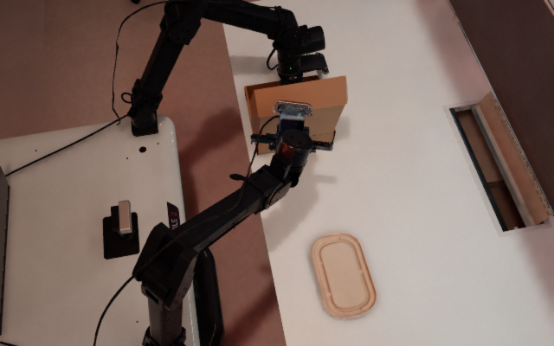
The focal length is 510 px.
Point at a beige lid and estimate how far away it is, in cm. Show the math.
Pixel: (344, 276)
Endpoints: (333, 231), (354, 317)
Size in pixels = √((354 − 333)² + (317 − 231)²) = 89 px
Real size ≈ 20.3 cm
Depth = focal length × real size / size in pixels = 510 × 20.3 / 89 = 116.3 cm
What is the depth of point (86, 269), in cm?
120.5
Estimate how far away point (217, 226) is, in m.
0.817
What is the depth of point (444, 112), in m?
1.396
